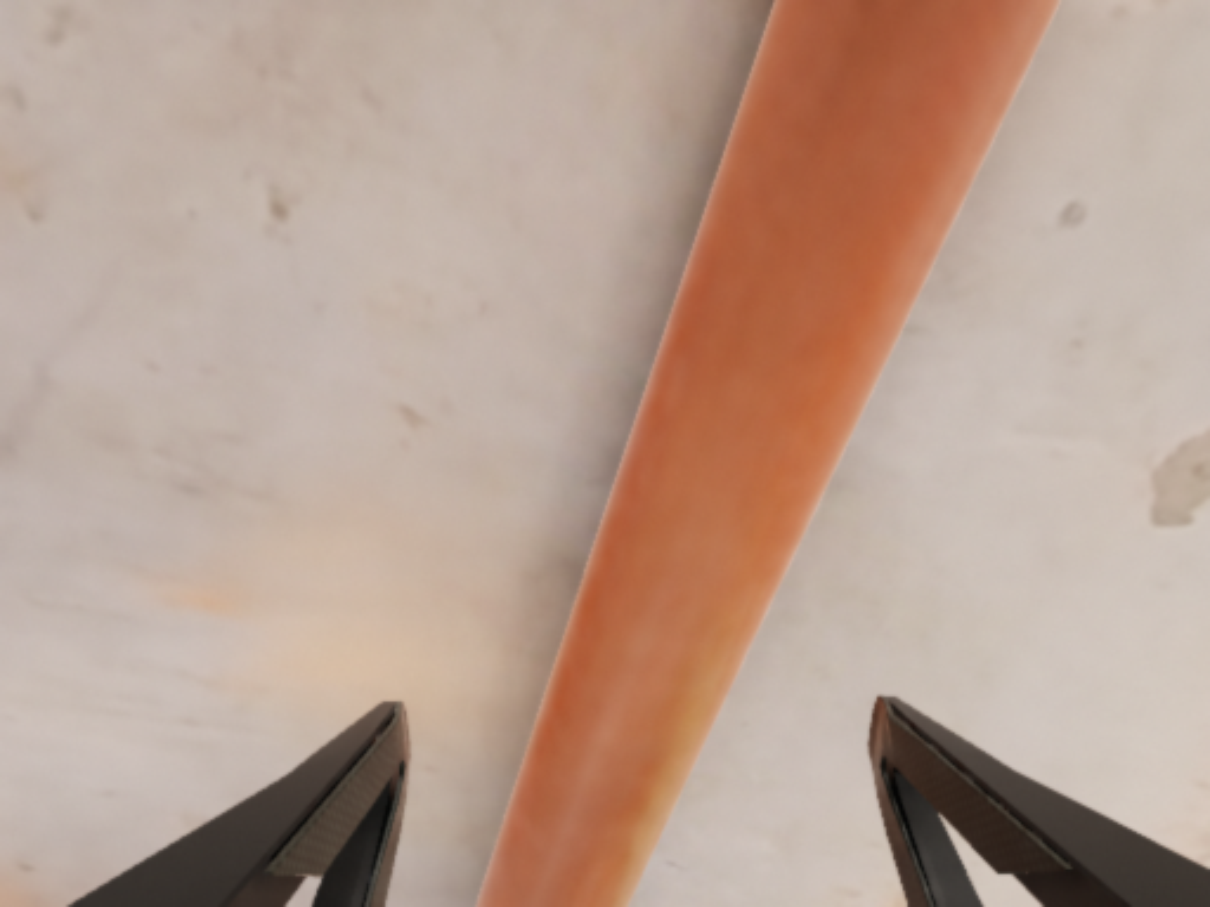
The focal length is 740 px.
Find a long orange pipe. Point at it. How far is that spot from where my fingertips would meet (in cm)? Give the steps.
Where the fingertips would meet: at (643, 733), depth ≈ 14.9 cm
Long orange pipe: at (844, 119), depth ≈ 14.8 cm
Forward = object depth - fingertip depth = 14.8 - 14.9 = -0.1 cm
Right of the fingertips ≈ 4.1 cm
Down from the fingertips ≈ -12.4 cm
Straight-line distance = sqrt(forward^2 + right^2 + down^2) = sqrt((-0.1)^2 + 4.1^2 + (-12.4)^2) = 13.1 cm
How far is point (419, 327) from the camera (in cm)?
22.5
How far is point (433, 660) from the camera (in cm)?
28.3
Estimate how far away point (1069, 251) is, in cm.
21.4
